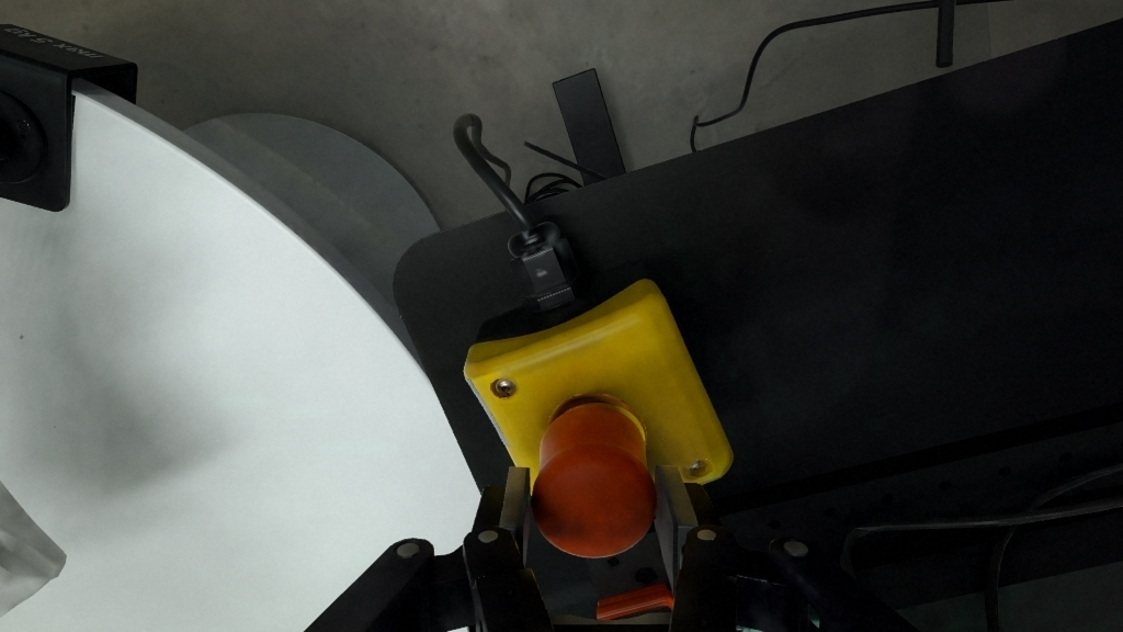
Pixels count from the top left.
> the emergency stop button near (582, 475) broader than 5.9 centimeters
no
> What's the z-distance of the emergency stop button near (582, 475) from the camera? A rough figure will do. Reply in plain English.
I'd say 19 centimeters.
